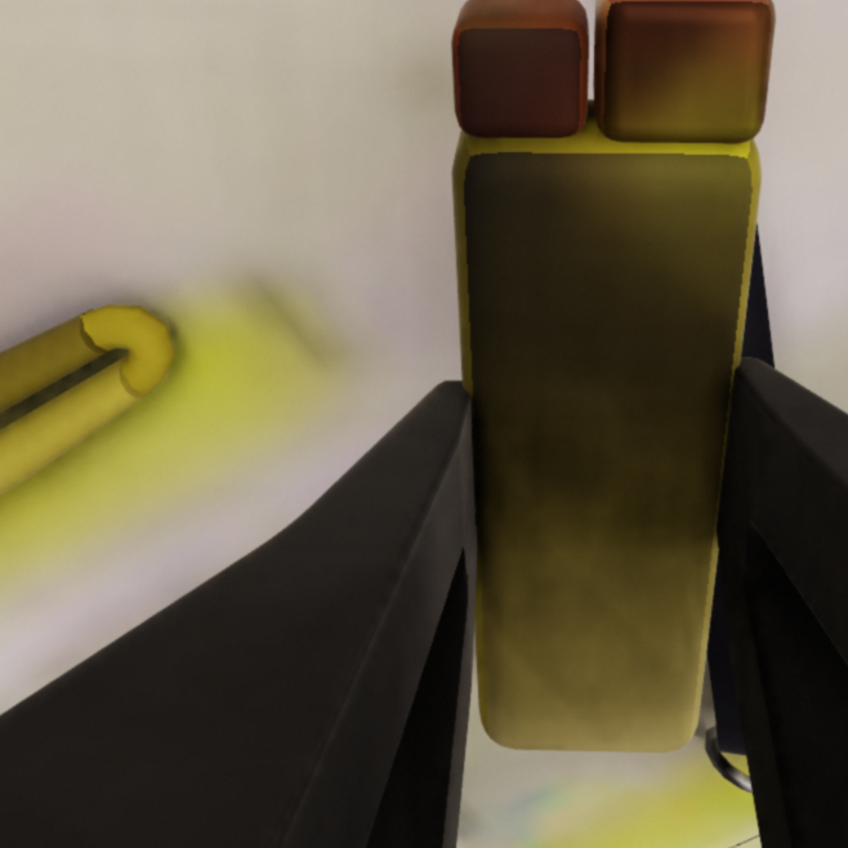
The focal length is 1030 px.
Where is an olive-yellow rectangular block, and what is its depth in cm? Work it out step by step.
Pixel: (633, 445)
Endpoints: (461, 358), (740, 358)
Apparent size = 740 - 461 = 279 px
Physical size ≈ 2.2 cm
Depth = focal length * physical size / apparent size = 1030 * 2.2 / 279 = 8.1 cm
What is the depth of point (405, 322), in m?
0.17
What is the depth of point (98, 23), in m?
0.15
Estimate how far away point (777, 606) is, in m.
0.08
